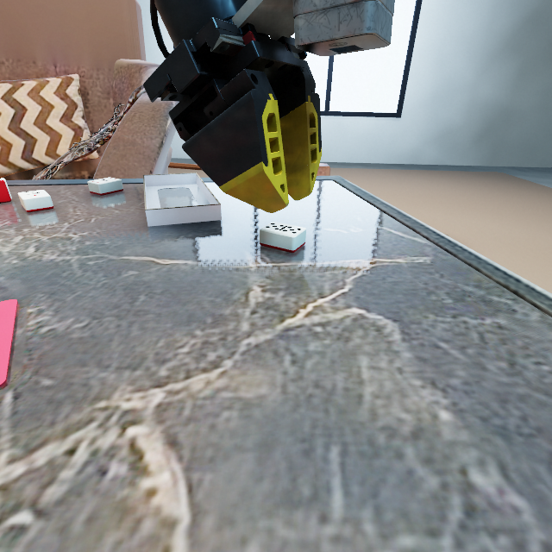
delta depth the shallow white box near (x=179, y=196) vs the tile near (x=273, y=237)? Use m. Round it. Depth-wise, the shallow white box near (x=179, y=196) exceeds the tile near (x=273, y=237) by 0.13 metres.
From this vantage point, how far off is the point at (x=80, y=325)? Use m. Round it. The point at (x=80, y=325) lies at roughly 0.15 metres from the camera.
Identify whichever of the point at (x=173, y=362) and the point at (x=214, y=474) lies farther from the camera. Of the point at (x=173, y=362) and the point at (x=214, y=474), the more remote from the camera is the point at (x=173, y=362).
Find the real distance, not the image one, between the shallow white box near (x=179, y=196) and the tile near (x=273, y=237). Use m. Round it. The straight-line distance between the shallow white box near (x=179, y=196) and the tile near (x=273, y=237) is 0.18 metres.
